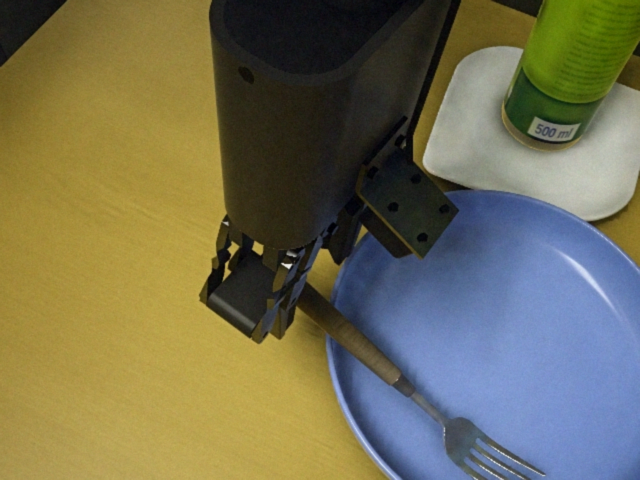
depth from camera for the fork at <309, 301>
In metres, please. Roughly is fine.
0.38
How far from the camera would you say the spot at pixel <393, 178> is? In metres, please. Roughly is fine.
0.26
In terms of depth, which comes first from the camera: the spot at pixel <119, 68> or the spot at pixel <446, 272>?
spot at pixel <446, 272>
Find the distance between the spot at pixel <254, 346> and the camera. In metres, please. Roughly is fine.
0.43
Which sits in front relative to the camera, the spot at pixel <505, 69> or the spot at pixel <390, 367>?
spot at pixel <390, 367>
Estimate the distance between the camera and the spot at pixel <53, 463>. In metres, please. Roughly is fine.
0.38
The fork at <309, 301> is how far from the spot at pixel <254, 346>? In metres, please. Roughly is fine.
0.06
